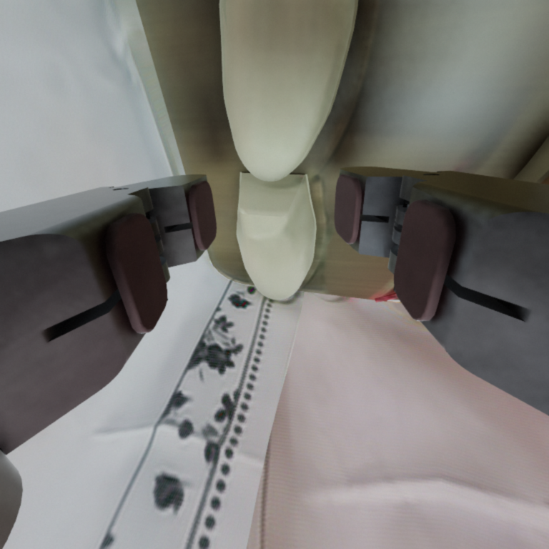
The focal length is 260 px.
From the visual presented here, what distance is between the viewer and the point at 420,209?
65mm

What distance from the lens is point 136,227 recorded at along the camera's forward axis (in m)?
0.066

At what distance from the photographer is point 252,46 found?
0.437 ft

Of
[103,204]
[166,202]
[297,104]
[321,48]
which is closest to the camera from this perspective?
[103,204]

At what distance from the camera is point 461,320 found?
5.6 cm

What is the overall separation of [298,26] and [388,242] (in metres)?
0.110

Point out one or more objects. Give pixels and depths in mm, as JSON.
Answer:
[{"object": "beige shoe tree", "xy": [287, 210], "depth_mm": 194}]

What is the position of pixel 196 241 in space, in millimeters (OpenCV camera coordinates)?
(-35, -15, 117)

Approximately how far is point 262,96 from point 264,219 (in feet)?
0.253

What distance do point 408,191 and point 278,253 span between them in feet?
0.460

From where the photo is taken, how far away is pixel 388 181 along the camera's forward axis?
3.96 inches

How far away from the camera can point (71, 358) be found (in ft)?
0.170

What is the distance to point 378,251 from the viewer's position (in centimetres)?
11.3

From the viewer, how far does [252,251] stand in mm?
229

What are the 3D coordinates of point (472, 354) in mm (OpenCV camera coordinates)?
(43, 17, 57)

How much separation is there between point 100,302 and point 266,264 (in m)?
0.187

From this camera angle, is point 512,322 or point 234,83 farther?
point 234,83

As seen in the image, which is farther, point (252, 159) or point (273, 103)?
point (252, 159)
